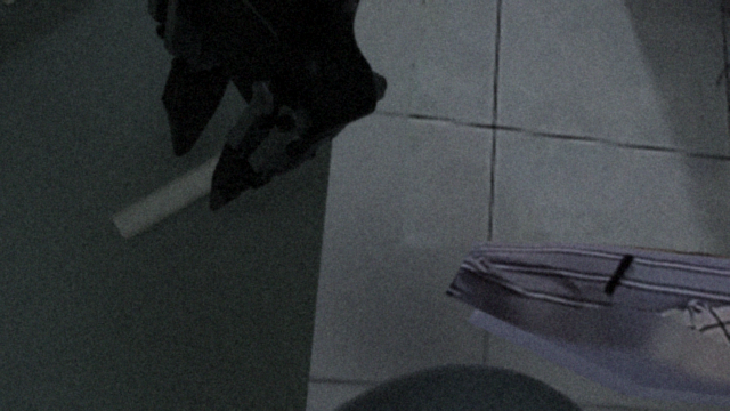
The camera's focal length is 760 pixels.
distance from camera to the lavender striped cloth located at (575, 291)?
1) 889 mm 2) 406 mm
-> 1) 889 mm
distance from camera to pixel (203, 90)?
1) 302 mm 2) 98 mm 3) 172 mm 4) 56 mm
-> 1) 302 mm
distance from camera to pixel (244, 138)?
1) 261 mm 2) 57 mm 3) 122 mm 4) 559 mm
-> 1) 261 mm
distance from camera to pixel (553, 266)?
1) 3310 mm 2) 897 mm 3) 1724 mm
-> 2) 897 mm
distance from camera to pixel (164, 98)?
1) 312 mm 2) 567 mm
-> 1) 312 mm
